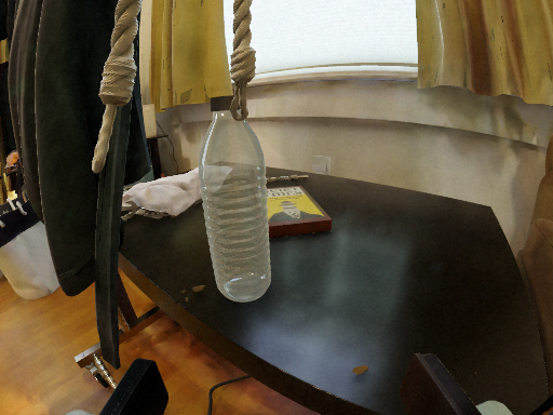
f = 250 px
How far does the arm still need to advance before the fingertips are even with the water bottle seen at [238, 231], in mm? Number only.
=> 139
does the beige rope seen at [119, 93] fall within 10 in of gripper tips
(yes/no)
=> yes
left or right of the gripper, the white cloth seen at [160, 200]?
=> left
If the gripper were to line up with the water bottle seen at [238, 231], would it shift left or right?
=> left
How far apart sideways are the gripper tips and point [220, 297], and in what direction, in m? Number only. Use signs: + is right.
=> -0.064
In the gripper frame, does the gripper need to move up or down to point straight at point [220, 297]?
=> down
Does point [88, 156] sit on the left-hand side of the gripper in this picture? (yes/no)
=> yes
